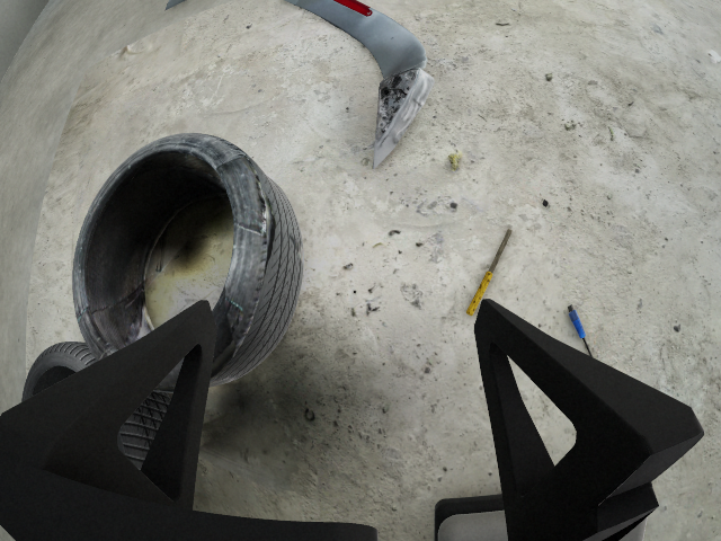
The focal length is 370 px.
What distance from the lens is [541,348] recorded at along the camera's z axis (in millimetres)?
78

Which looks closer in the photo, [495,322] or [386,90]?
[495,322]

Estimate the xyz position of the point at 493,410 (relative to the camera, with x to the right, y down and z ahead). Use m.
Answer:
(0.041, 0.043, 0.102)

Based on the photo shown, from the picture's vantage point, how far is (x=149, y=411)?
0.771 m

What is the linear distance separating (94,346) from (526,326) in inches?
36.26

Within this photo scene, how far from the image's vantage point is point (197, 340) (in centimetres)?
10.1

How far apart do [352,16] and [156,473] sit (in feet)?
4.439

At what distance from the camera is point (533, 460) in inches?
3.48

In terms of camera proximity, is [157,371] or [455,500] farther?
[455,500]

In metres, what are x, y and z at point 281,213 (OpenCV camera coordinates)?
(-0.168, -0.120, 0.755)

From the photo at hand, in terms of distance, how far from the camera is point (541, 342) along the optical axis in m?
0.081

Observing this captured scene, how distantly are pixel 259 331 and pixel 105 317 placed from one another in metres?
0.531

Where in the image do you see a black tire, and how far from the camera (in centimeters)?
(114, 225), 90.1 centimeters

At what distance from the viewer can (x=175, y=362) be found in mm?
86

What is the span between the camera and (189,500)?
0.277ft

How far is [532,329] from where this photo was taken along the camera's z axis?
88 millimetres

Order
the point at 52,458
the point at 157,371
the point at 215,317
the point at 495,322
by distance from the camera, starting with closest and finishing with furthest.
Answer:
the point at 52,458
the point at 157,371
the point at 495,322
the point at 215,317

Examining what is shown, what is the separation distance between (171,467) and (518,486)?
99 mm
